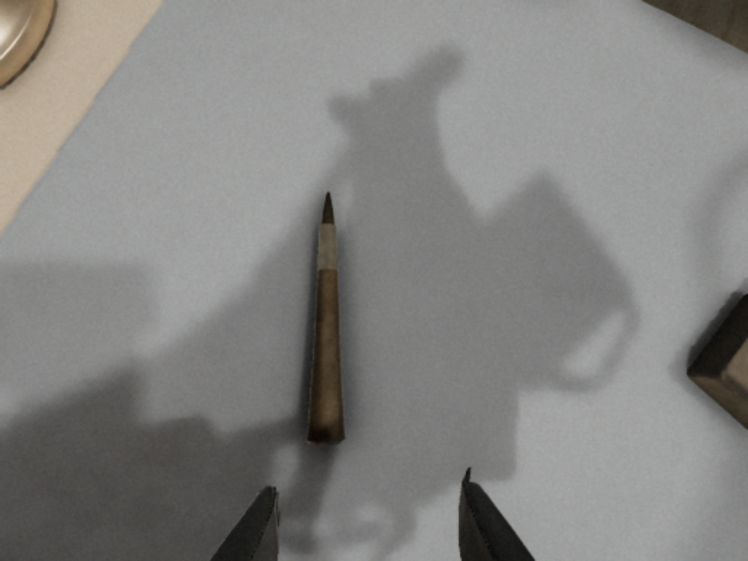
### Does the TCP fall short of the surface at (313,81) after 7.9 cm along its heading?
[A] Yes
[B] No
[A]

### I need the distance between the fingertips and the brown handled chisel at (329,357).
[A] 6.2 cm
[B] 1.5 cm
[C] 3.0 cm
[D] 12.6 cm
[A]

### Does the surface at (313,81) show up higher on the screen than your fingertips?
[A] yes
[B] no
[A]

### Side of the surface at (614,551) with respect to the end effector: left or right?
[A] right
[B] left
[A]

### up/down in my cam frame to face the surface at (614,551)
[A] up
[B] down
[B]

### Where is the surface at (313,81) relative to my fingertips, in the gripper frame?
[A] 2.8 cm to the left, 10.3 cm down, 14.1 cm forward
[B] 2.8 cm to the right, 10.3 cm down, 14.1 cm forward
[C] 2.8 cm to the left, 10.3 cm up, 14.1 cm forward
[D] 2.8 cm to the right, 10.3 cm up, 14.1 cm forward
[C]

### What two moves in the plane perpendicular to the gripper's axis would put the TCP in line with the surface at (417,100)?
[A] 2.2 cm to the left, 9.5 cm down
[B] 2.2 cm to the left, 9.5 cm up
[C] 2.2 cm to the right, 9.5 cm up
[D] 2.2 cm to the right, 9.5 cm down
[C]

